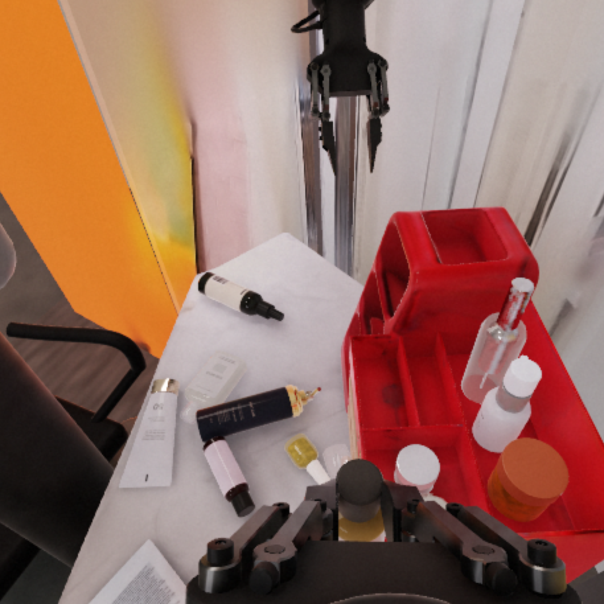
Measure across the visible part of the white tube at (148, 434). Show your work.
Real span ≈ 12.0 cm
Edge pixels: (145, 487), (152, 393)
Span in the image = √((152 - 145)² + (487 - 393)²) = 94 px
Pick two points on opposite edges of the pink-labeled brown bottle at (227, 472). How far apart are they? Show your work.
Real span ≈ 7.8 cm
Edge pixels: (210, 438), (238, 494)
Span in the image = √((238 - 210)² + (494 - 438)²) = 63 px
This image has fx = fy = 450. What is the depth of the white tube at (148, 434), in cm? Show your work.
Depth = focal length × real span / span in the image = 450 × 12.0 / 94 = 57.4 cm
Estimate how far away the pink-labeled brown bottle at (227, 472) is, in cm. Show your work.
Depth = focal length × real span / span in the image = 450 × 7.8 / 63 = 55.7 cm
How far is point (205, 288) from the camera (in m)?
0.736
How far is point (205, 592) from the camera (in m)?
0.103
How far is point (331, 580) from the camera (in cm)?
10.9
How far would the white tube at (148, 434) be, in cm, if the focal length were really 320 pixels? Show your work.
Depth = focal length × real span / span in the image = 320 × 12.0 / 94 = 40.9 cm
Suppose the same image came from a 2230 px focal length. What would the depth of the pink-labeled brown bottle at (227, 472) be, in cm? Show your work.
Depth = focal length × real span / span in the image = 2230 × 7.8 / 63 = 276.1 cm
